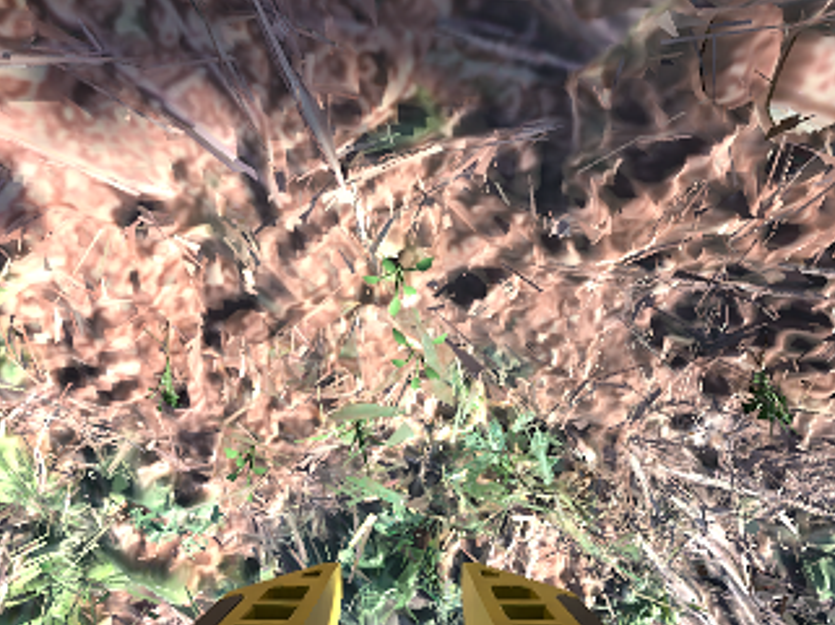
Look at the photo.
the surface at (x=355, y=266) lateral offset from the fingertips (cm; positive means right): -2.9
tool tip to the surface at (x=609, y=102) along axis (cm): 6.8
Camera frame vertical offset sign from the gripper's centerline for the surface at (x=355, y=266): up
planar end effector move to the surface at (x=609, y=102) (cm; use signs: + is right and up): [9.2, 16.9]
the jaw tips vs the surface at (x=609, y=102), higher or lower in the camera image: lower
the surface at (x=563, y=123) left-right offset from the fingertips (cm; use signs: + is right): 7.2
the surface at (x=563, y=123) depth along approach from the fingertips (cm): 7.0
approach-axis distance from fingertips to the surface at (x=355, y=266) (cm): 12.8
